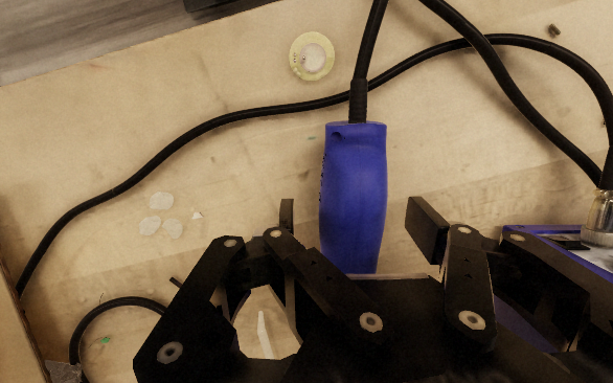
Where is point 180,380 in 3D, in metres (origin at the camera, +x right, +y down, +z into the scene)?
(-0.029, 0.044, 0.063)

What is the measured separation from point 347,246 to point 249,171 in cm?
8.4

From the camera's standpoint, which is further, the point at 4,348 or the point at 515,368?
the point at 4,348

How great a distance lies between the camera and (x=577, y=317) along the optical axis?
0.309 feet

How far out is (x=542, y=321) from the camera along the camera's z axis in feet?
0.329

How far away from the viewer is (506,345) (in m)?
0.070

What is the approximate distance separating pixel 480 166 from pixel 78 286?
0.306 meters

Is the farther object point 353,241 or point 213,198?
point 213,198

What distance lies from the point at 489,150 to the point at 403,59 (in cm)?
8.2

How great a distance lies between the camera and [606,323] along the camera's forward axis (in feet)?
0.241

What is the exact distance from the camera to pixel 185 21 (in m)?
0.985

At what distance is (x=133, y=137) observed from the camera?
0.178 meters

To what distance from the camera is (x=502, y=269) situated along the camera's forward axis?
11.5 centimetres

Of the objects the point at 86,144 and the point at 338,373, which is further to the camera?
the point at 86,144

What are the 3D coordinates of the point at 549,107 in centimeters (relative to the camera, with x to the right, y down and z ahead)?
(15.3, -5.3, 17.4)

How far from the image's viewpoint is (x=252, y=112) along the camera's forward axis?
0.166 metres

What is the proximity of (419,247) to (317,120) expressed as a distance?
0.097 metres
